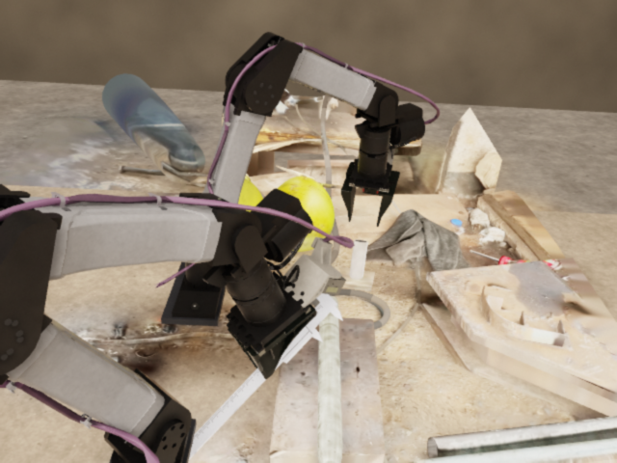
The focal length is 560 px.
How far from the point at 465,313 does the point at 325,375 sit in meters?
0.33

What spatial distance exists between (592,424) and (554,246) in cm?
56.9

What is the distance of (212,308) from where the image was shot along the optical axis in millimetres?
985

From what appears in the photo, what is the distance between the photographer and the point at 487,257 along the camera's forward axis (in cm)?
128.7

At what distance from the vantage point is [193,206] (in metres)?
0.56

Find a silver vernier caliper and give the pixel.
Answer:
(214,421)

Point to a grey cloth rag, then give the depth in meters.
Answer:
(428, 246), 1.300 meters

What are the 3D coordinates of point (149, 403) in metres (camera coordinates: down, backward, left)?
(0.179, -0.587, 0.165)

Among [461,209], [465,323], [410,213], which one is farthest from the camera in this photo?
[461,209]

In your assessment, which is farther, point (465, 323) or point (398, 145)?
point (398, 145)

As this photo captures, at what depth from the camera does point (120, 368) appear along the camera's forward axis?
0.56 meters

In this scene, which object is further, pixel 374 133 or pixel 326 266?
pixel 374 133

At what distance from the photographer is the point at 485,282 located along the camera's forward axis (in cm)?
108.7

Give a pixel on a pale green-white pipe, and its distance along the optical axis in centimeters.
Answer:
[332, 452], 70.1 centimeters

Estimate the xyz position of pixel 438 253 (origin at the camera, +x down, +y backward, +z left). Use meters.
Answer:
(0.049, -1.285, -0.295)

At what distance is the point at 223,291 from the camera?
104.7cm

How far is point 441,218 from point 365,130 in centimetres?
50.5

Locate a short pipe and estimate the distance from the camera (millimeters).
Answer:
(360, 278), 1214 millimeters

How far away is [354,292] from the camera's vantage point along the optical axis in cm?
115.4

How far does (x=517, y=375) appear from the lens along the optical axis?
980 millimetres

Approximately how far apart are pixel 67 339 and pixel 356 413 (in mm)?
447
